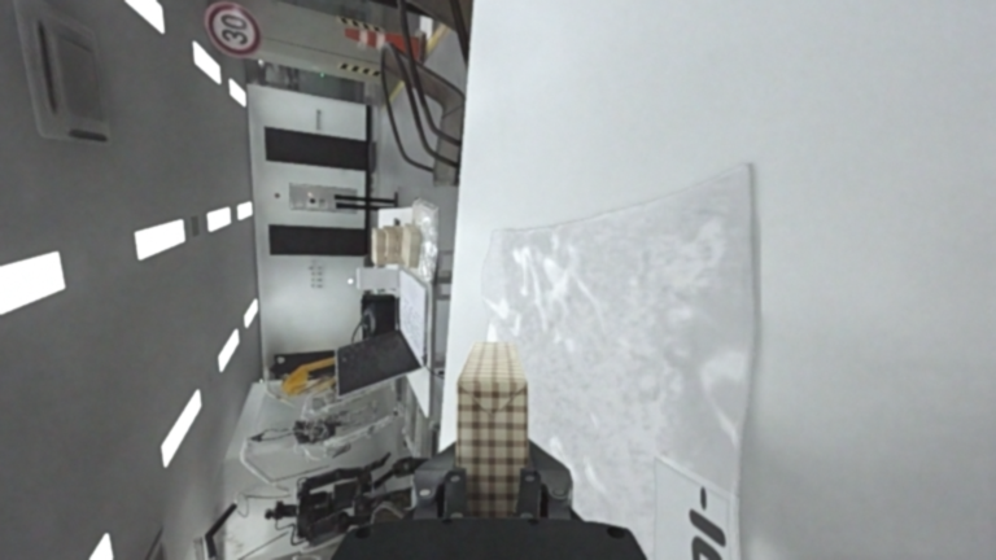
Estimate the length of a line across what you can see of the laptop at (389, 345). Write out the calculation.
Physical span ≈ 32.1 cm
Opposite edges: (347, 396), (427, 301)
Apparent span = √((427 − 347)² + (396 − 301)²) = 124 px
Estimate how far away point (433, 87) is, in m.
1.70
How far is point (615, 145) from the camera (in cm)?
18.7
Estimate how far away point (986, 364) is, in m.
0.08
